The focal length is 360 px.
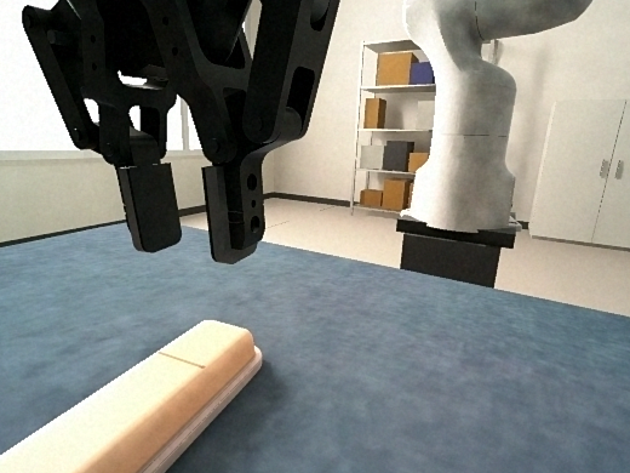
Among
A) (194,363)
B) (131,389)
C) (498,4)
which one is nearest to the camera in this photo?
(131,389)

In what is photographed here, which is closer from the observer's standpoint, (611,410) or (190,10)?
(190,10)

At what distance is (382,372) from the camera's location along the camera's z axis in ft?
0.74

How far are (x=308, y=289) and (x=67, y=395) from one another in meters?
0.20

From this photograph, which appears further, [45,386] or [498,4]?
[498,4]

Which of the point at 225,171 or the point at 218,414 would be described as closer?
the point at 225,171

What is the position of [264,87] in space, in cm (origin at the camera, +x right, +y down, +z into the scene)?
(-1.5, -4.4, 10.7)

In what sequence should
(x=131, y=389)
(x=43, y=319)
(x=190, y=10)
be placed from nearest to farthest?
(x=190, y=10), (x=131, y=389), (x=43, y=319)

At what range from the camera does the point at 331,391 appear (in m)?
0.21

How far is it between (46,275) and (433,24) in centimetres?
58.9

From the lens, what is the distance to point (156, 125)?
0.15 m

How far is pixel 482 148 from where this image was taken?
523 millimetres

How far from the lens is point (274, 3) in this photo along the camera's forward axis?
0.323 ft

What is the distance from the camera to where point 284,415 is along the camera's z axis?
187mm

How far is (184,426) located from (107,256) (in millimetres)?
313

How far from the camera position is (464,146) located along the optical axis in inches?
20.77

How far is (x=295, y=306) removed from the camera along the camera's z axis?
0.31 metres

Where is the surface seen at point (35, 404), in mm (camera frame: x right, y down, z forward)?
(-147, 88, 185)

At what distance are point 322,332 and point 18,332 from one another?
21.7 centimetres

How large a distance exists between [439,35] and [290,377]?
1.719 ft

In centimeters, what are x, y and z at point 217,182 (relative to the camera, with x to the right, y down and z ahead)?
(-3.4, -1.9, 12.5)

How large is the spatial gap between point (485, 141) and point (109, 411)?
53.9 cm

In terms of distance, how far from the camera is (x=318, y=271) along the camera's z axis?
15.58 inches
